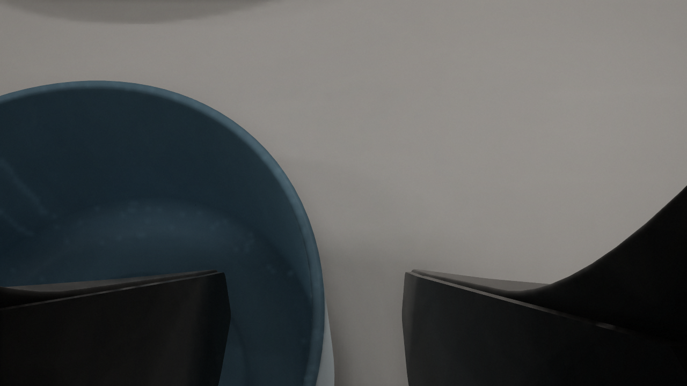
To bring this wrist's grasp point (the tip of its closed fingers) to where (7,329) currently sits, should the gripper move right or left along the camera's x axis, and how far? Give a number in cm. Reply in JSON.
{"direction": "left", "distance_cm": 1.8}

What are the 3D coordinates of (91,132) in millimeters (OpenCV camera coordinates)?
(-61, -15, 158)

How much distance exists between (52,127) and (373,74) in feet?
0.324

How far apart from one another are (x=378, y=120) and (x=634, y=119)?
0.076 m

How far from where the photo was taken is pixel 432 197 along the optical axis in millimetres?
187

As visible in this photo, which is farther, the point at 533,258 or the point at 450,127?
the point at 450,127

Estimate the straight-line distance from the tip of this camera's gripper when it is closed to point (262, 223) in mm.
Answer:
50

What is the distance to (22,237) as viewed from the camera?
0.178 meters

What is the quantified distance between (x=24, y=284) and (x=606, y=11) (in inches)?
7.75

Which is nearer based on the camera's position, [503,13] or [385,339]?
[385,339]

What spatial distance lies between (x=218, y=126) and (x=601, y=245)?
0.106 m

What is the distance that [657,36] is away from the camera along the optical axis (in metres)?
0.207

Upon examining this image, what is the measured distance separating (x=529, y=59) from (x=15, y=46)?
0.178 m

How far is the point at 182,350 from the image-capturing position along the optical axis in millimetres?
88

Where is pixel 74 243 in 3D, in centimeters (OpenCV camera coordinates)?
(-7.6, 1.4, 18.5)

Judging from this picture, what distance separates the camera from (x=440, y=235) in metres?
0.181

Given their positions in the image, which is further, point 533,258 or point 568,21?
point 568,21

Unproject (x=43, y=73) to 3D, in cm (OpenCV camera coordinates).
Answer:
(-10.3, -4.1, 22.5)

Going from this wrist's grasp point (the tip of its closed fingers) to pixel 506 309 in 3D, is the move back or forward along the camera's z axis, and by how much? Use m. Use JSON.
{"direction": "back", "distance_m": 0.067}

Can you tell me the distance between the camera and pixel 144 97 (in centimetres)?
14.5

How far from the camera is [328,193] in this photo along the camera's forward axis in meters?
0.191

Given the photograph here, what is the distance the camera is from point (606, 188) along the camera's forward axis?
0.183 meters

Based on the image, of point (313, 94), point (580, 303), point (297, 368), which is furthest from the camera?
point (313, 94)

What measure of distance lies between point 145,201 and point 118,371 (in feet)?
0.404

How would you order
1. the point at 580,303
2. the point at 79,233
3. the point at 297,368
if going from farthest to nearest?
the point at 79,233 → the point at 297,368 → the point at 580,303

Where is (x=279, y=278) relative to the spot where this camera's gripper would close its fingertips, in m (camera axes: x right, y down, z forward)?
(-0.012, 0.005, 0.055)

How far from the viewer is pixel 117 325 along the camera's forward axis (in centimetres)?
6.5
